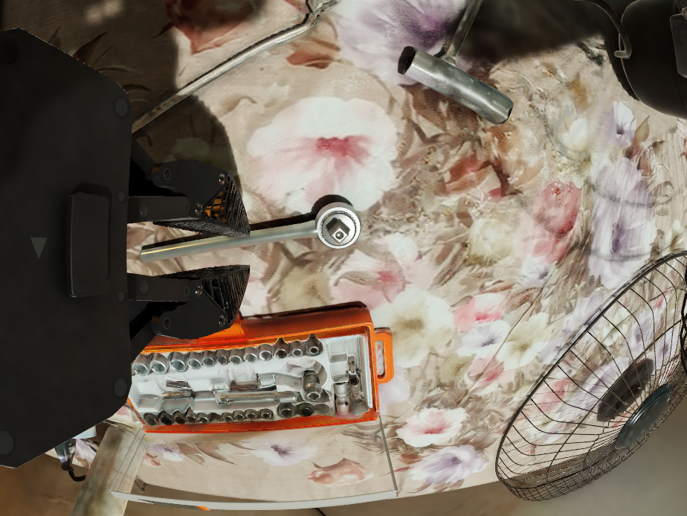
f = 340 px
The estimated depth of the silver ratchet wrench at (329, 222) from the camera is 0.224 m.
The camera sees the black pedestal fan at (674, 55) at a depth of 0.134 m.
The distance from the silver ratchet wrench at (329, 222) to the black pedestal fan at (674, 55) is 0.300 m.
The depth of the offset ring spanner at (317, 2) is 0.173 m.
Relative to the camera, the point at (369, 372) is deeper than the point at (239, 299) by 0.100 m.
